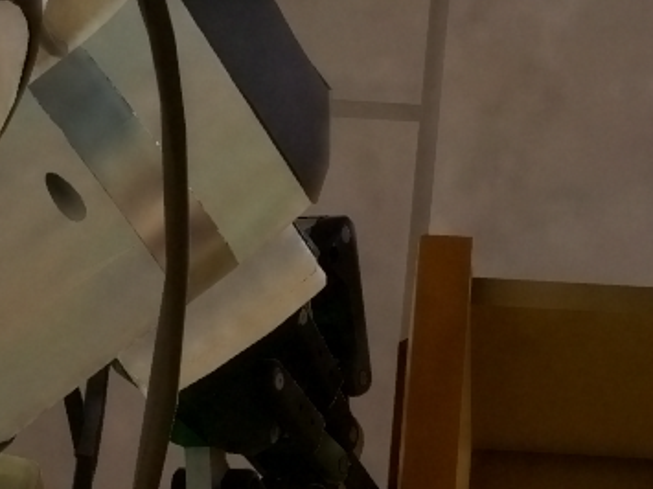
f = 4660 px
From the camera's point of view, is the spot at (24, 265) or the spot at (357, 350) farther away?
spot at (357, 350)
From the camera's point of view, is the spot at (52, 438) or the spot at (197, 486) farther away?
spot at (52, 438)
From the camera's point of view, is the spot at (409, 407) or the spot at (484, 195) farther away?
spot at (484, 195)
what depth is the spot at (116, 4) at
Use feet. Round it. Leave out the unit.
4
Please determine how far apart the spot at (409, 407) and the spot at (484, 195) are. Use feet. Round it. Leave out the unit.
3
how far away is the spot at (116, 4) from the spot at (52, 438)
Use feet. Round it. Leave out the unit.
4
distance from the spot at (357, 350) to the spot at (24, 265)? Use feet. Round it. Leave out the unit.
1
